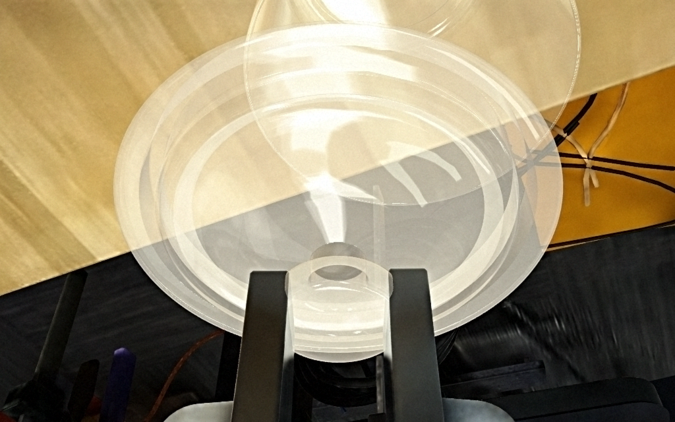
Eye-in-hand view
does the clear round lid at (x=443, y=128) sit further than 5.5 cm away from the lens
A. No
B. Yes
B.
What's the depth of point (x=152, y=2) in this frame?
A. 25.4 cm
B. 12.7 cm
A.
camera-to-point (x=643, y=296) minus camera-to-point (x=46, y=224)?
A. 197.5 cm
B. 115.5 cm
B.
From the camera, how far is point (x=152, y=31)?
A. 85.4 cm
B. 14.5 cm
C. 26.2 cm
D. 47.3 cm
C.
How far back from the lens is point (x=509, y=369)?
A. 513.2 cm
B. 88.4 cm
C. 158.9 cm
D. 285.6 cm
C.
